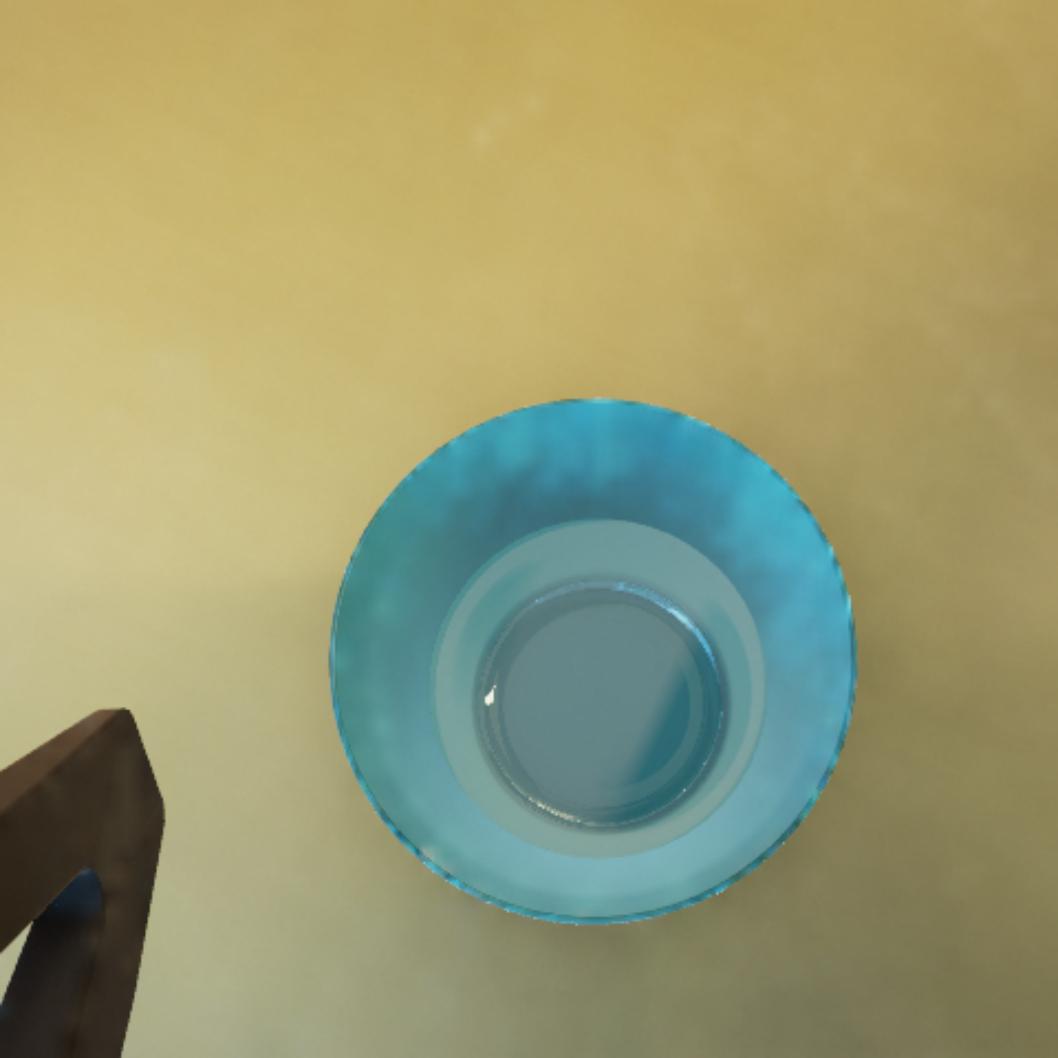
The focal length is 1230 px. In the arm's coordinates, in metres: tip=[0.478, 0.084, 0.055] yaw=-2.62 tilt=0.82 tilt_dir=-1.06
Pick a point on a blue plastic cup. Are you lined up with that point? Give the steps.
Blue plastic cup: at (620, 627)
Going straight down, the gripper lands at: (623, 778)
Error right in the picture ≈ 0.001 m
Error up in the picture ≈ 0.026 m
Picture right, in the arm's axes = (cos(yaw), sin(yaw)) = (cos(-2.62), sin(-2.62)) = (-0.867, -0.498)
Picture up, in the arm's axes = (-sin(yaw), cos(yaw)) = (0.498, -0.867)
Move = error right * picture right + error up * picture up = 0.001 * (-0.867, -0.498) + 0.026 * (0.498, -0.867) = (0.012, -0.023) m
Goal = tip + move = (0.478, 0.084) + (0.012, -0.023) = (0.490, 0.061) m
Distance to move = sqrt(0.012^2 + (-0.023)^2) = 0.026 m
Lined up (within 0.02 m)? 0.026 >= 0.02, so no
